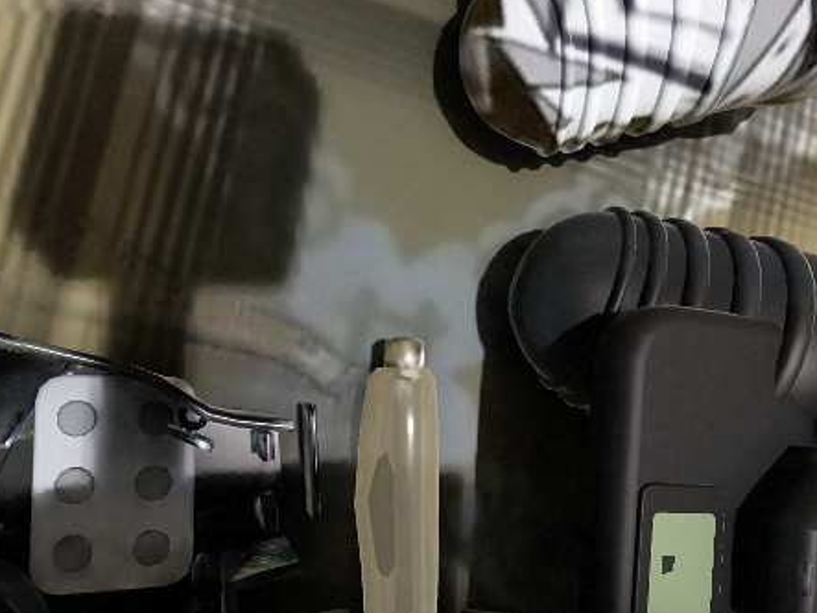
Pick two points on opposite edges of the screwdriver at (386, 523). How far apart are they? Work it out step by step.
True span ~ 1.5 cm
Edge pixels: (356, 523), (438, 523)
Span in pixels = 438 - 356 = 82 px
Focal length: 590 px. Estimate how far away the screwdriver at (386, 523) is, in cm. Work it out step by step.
Distance = focal length * true span / span in pixels = 590 * 1.5 / 82 = 10.8 cm
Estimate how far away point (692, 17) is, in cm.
9.2
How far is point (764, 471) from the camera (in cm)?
9.0
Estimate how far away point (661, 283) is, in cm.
9.4
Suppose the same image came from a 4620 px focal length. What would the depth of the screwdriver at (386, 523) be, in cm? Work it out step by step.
Distance = focal length * true span / span in pixels = 4620 * 1.5 / 82 = 84.5 cm
